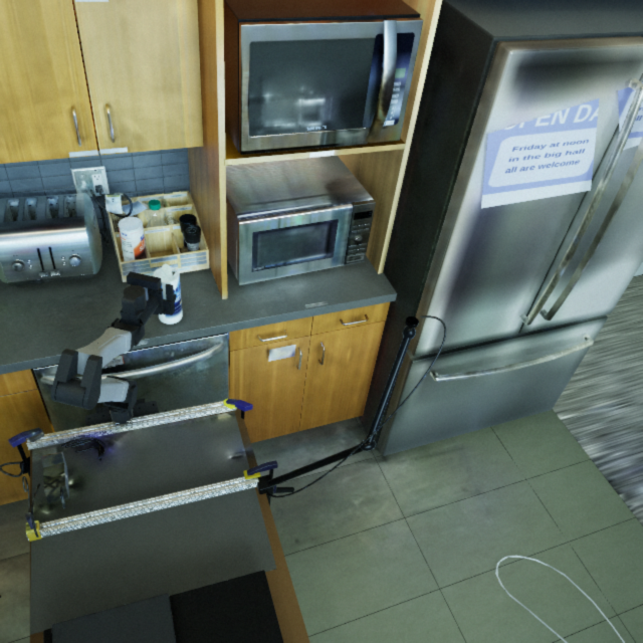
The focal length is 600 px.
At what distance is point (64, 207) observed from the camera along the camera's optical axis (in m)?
1.987

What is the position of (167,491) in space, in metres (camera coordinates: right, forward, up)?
(-0.407, 1.596, -0.450)

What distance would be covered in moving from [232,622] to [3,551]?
132.7 cm

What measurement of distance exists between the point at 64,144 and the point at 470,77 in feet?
3.650

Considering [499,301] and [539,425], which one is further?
[539,425]

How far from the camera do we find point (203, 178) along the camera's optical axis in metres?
1.957

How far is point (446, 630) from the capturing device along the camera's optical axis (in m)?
2.165

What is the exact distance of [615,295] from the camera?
7.721ft

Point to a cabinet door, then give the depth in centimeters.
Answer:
(160, 93), 167.7 centimeters

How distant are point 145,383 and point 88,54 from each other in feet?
3.282

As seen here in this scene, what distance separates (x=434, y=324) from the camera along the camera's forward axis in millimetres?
2057

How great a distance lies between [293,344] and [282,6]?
1.089 metres

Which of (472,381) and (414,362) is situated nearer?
(414,362)

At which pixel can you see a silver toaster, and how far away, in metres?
(63, 223), 1.913 metres

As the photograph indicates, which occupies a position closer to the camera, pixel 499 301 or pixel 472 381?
pixel 499 301

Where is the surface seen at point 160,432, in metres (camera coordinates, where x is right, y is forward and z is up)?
(-0.461, 1.726, -0.317)

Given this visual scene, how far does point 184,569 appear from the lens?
1.454m

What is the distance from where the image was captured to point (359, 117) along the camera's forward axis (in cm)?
173.4

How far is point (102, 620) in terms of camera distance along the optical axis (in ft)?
4.200
